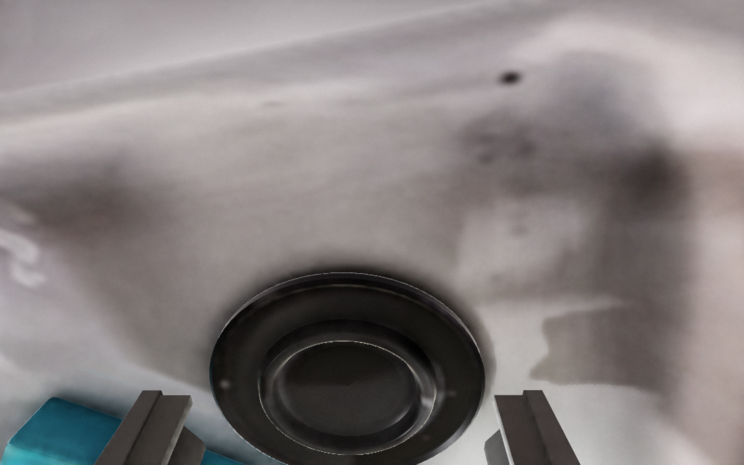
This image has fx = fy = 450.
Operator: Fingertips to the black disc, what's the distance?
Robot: Around 0.3 inches.
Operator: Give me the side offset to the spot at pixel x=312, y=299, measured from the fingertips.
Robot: 0.3 inches left.
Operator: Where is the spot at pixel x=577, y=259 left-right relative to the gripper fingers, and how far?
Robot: 2.4 inches right.
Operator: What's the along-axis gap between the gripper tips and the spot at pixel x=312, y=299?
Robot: Around 0.2 inches.
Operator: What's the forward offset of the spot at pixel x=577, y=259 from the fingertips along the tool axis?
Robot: Around 0.3 inches.
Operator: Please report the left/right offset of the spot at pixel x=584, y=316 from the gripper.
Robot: 2.6 inches right.
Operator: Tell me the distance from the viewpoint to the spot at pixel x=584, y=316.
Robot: Around 4.9 inches.
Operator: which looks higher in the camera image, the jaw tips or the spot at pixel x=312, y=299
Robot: The spot at pixel x=312, y=299.
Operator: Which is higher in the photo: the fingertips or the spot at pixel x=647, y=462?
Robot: The fingertips.
